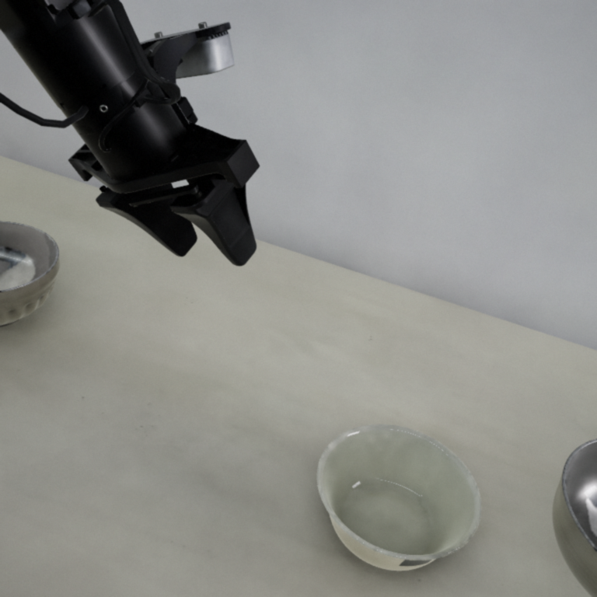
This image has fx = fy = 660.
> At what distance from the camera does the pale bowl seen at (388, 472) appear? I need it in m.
0.567 meters.
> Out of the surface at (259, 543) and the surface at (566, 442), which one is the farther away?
The surface at (566, 442).
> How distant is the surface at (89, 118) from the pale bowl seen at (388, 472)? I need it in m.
0.371 meters.
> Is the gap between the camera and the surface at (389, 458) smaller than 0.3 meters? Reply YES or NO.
NO.
